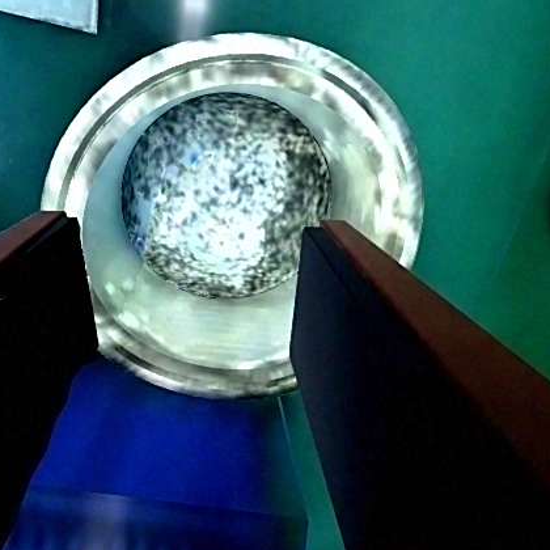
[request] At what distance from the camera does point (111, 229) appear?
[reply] 12.7 centimetres
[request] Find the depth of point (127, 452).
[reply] 11.8 centimetres
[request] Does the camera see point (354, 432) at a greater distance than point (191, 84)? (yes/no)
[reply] no
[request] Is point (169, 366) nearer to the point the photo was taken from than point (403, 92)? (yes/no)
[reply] yes
